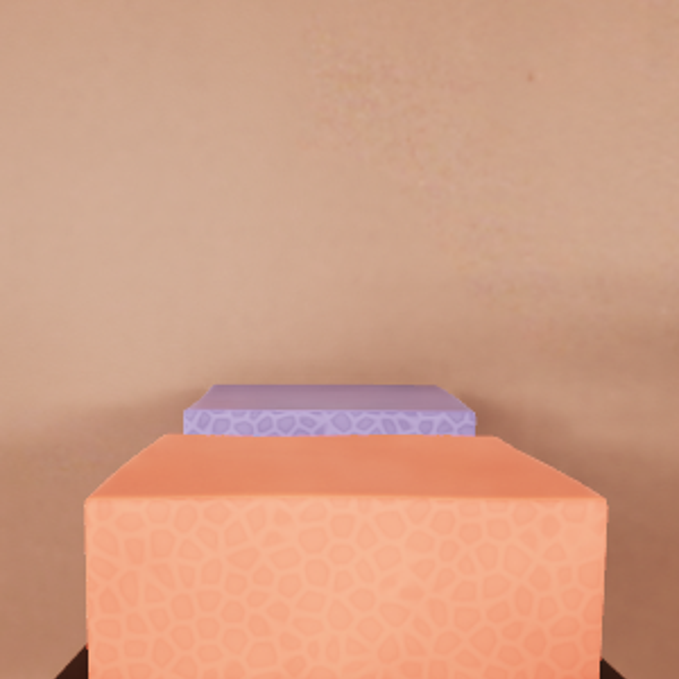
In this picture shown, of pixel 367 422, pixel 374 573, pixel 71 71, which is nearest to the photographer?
pixel 374 573

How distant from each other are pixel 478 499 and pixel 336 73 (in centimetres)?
16.4

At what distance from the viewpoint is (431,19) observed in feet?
0.800

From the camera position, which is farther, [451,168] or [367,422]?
[451,168]

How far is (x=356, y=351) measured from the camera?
24.6 centimetres

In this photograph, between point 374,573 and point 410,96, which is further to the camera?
point 410,96

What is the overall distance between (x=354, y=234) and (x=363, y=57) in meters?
0.044

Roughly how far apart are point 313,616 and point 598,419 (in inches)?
6.39

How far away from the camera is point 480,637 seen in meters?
0.104

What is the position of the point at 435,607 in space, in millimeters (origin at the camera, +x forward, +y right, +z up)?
(104, 11, -31)

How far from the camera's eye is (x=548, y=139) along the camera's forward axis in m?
0.246

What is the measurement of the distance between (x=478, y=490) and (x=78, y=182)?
16.8 centimetres

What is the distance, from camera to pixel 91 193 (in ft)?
0.794

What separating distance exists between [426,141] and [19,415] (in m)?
0.130

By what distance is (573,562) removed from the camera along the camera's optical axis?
10.5 cm

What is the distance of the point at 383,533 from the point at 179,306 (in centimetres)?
15.1

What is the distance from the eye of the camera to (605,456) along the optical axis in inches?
9.80

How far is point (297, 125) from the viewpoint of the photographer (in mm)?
243

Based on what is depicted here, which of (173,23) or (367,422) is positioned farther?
(173,23)

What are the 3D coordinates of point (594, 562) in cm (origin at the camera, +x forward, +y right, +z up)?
(10.5, 2.9, -2.6)

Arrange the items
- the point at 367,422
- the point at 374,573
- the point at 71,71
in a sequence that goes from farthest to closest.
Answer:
the point at 71,71 → the point at 367,422 → the point at 374,573

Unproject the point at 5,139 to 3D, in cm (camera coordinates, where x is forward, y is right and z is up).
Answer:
(24.1, -8.7, 5.2)

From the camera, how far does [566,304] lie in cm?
24.7
